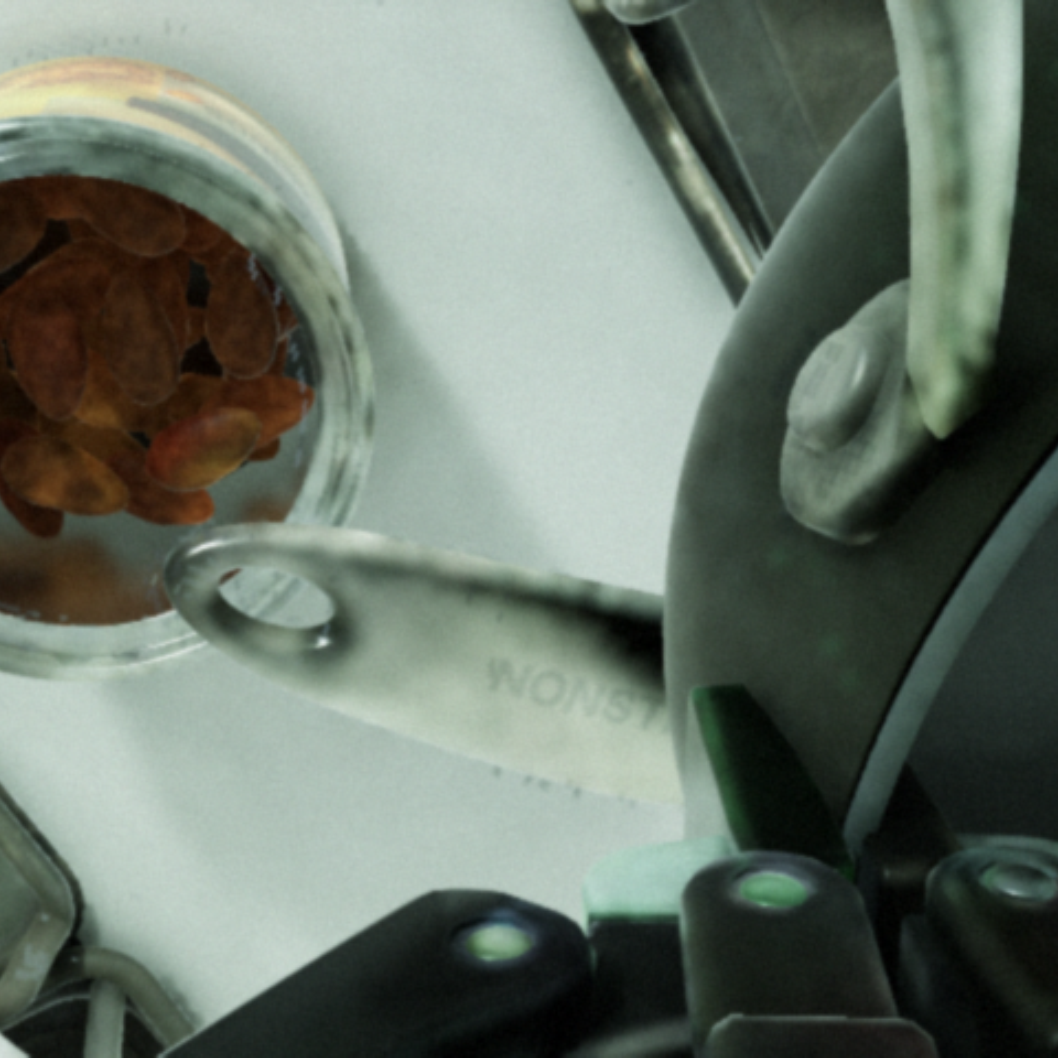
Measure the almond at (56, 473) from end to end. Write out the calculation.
Actual span ≈ 2.1 cm
Edge pixels: (2, 458), (129, 494)
Span in pixels = √((129 − 2)² + (494 − 458)²) = 132 px
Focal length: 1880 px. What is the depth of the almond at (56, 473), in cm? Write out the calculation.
Depth = focal length × actual span ÷ span in pixels = 1880 × 2.1 ÷ 132 = 29.9 cm
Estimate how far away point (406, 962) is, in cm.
11.3
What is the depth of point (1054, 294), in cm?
13.4
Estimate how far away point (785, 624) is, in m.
0.154
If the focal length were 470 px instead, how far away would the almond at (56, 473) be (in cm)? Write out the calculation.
Depth = focal length × actual span ÷ span in pixels = 470 × 2.1 ÷ 132 = 7.5 cm
